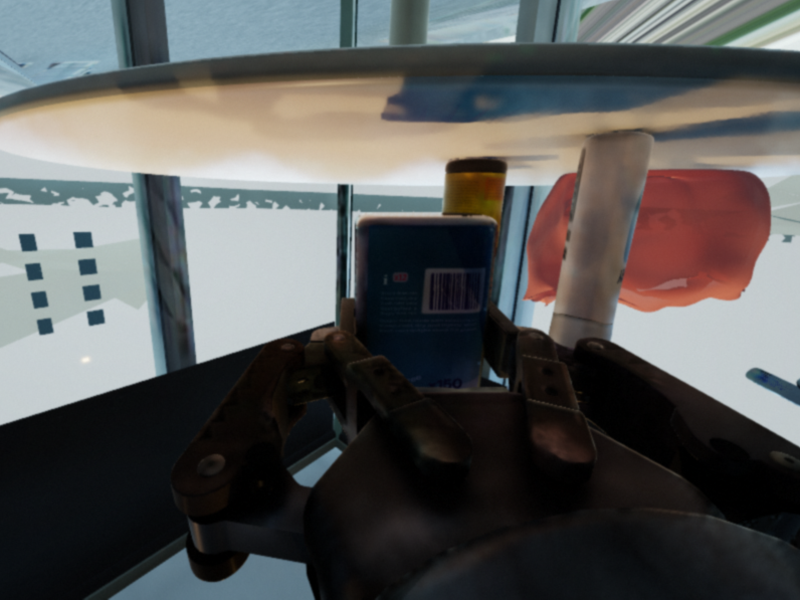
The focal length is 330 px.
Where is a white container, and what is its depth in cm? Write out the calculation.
Pixel: (615, 202)
Edge pixels: (581, 317), (620, 131)
Size in the image = sqrt((620 - 581)**2 + (317 - 131)**2) = 190 px
Physical size ~ 8.9 cm
Depth = focal length * physical size / size in the image = 330 * 8.9 / 190 = 15.5 cm
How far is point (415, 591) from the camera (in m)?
0.038
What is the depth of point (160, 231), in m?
1.266
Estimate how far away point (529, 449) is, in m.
0.072
